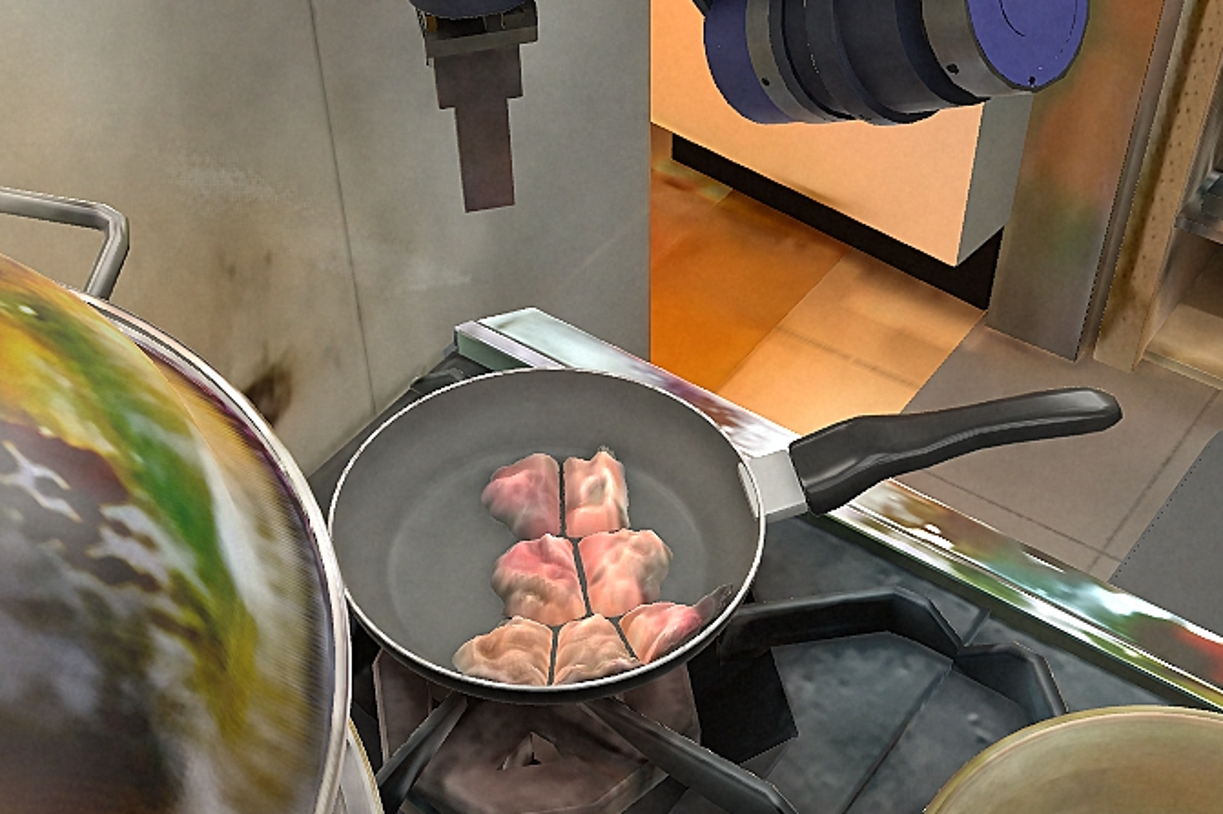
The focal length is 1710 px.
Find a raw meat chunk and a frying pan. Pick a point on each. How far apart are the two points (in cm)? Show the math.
Raw meat chunk: pixel (531, 516), depth: about 75.1 cm
Frying pan: pixel (403, 538), depth: about 75.4 cm
Difference across the image: about 5.7 cm
Depth difference = 75.4 - 75.1 = 0.3 cm
Total distance = sqrt(difference across the image^2 + depth difference^2) = sqrt(5.7^2 + 0.3^2) = 5.7 cm
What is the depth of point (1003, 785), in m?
0.616
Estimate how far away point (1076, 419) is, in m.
0.715
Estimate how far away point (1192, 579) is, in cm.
132.9
